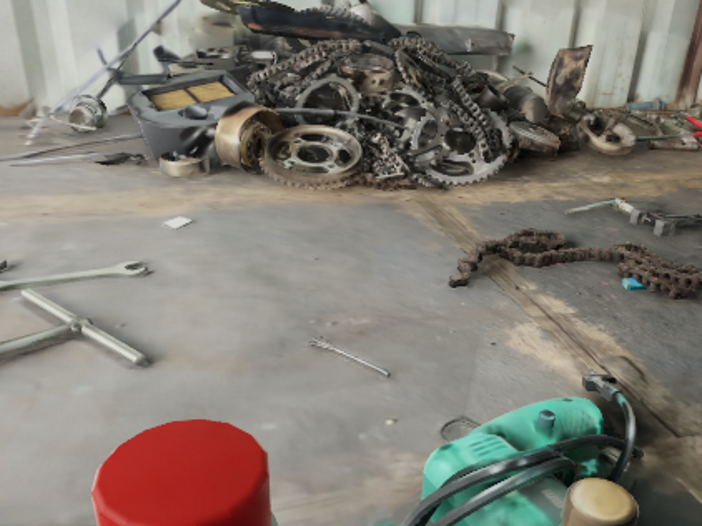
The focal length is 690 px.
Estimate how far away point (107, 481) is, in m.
0.15
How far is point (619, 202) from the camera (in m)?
1.04
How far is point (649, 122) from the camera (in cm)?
159.9
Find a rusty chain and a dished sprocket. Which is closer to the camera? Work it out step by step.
Rusty chain: at (649, 262), depth ≈ 84.1 cm
Dished sprocket: at (338, 170), depth ≈ 106.6 cm
Depths: 84.1 < 106.6
Closer: rusty chain
